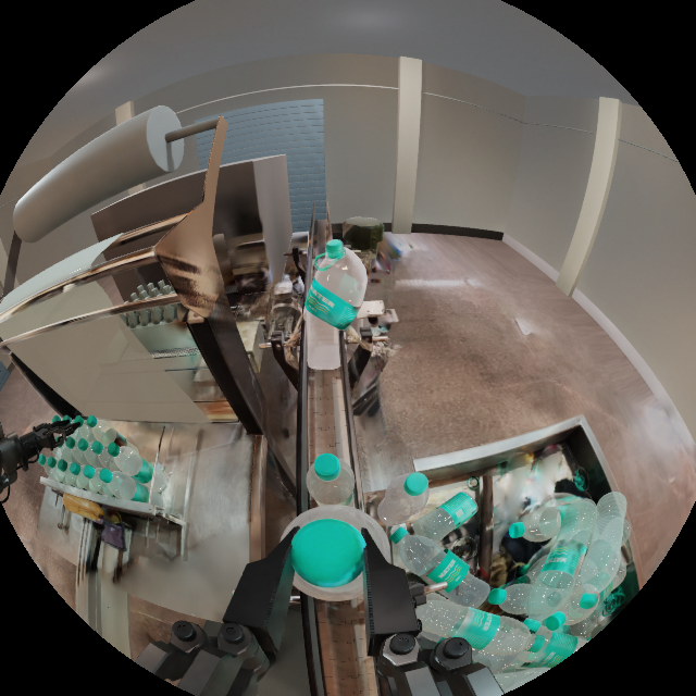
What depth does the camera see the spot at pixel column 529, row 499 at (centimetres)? 43 cm.
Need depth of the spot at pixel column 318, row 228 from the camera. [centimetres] 145 cm.
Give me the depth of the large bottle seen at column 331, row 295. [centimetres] 55 cm.
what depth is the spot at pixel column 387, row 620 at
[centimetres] 4 cm.
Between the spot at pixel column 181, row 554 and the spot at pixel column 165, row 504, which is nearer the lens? The spot at pixel column 181, row 554.
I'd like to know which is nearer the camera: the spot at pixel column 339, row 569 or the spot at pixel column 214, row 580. The spot at pixel column 339, row 569.
